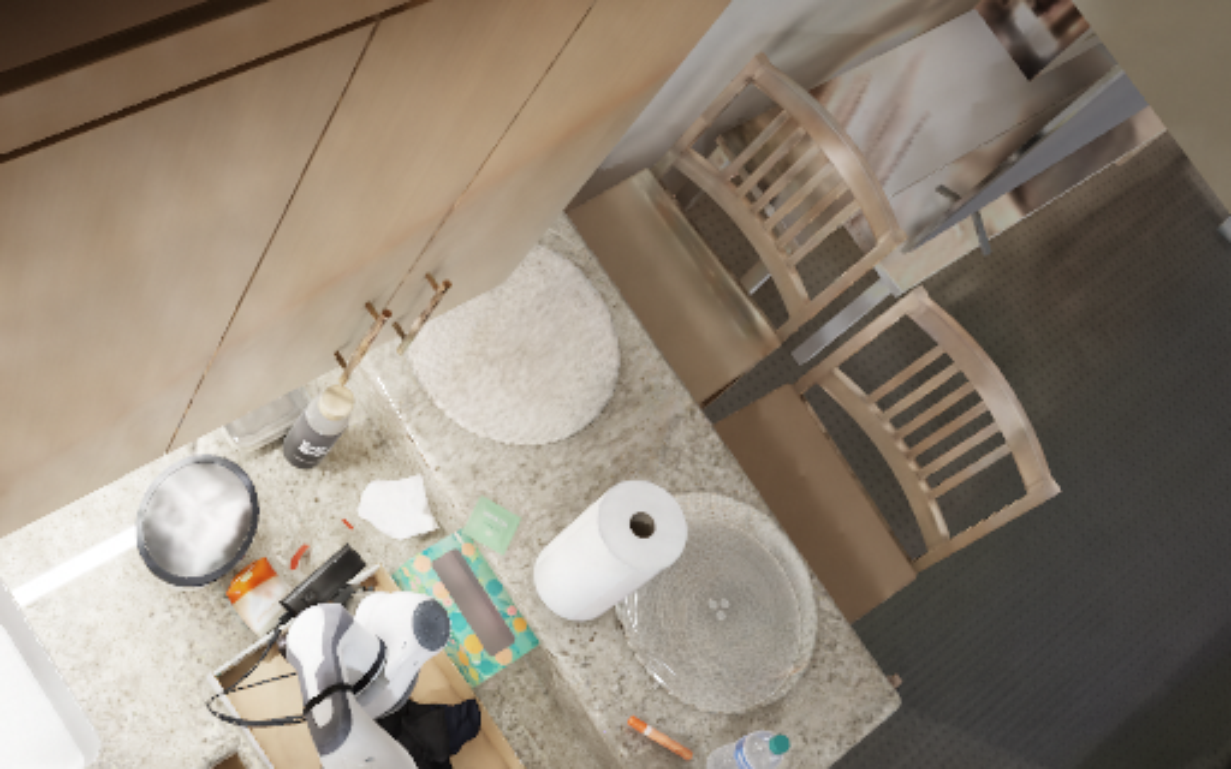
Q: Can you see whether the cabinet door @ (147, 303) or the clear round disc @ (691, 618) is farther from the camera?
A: clear round disc
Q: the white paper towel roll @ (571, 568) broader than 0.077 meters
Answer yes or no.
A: yes
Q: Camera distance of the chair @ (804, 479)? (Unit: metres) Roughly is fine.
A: 3.3
